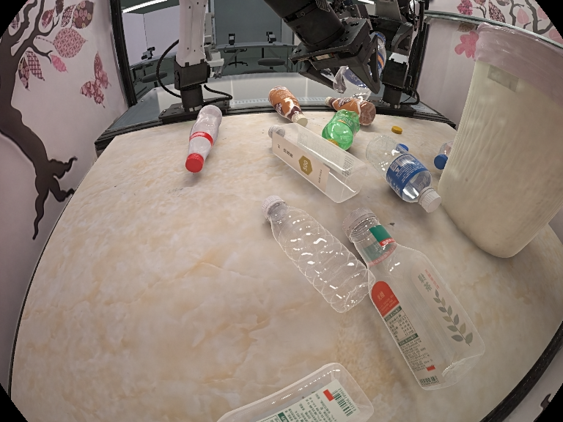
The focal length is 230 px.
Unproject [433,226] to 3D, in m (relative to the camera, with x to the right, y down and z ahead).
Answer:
(0.229, 0.024, 0.289)

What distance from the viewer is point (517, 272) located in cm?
21.8

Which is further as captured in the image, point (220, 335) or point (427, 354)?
point (220, 335)

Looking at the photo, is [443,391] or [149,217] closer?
[443,391]

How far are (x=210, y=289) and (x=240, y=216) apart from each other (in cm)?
10.8

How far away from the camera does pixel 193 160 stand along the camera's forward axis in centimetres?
33.4

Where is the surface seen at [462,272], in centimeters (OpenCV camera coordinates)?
(24.5, 8.3, 23.1)

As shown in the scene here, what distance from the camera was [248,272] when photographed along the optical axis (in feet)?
0.78

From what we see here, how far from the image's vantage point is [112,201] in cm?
31.3

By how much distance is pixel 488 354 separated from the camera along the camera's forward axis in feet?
0.48

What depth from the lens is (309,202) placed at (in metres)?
0.32

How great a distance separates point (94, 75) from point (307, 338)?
2.757 feet

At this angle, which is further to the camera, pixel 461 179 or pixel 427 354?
pixel 461 179

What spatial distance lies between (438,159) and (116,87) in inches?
39.20

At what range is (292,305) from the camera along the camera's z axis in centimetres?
21.3

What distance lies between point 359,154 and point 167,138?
42.3 centimetres

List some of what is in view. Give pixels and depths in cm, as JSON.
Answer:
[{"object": "green plastic bottle", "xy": [344, 119], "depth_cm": 39.4}, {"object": "cream bin", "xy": [497, 127], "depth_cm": 17.7}, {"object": "container", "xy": [481, 50], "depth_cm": 16.0}, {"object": "clear ribbed plastic bottle", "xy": [328, 264], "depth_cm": 18.8}]

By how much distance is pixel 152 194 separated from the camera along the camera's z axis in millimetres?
326
